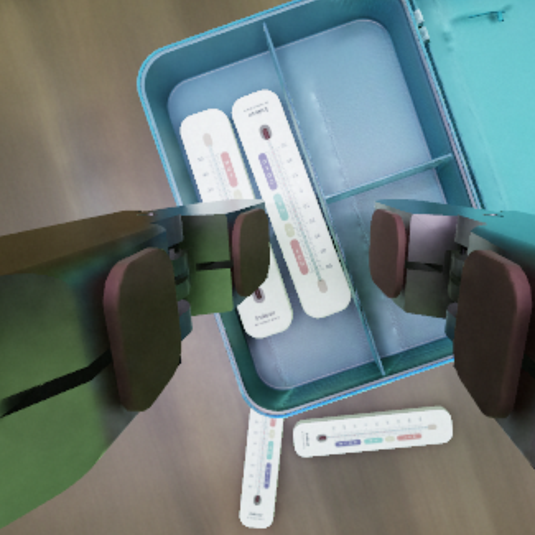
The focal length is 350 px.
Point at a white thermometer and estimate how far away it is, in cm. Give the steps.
Position in the image: (387, 432)
Edge pixels: (293, 439), (450, 423)
Size in pixels = √((450 - 293)² + (439 - 423)²) = 158 px
Real size ≈ 14.3 cm
Distance from the camera = focal length · real size / size in pixels = 350 · 14.3 / 158 = 31.7 cm
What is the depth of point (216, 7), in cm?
32.5
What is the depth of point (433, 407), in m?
0.317
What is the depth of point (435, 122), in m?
0.200
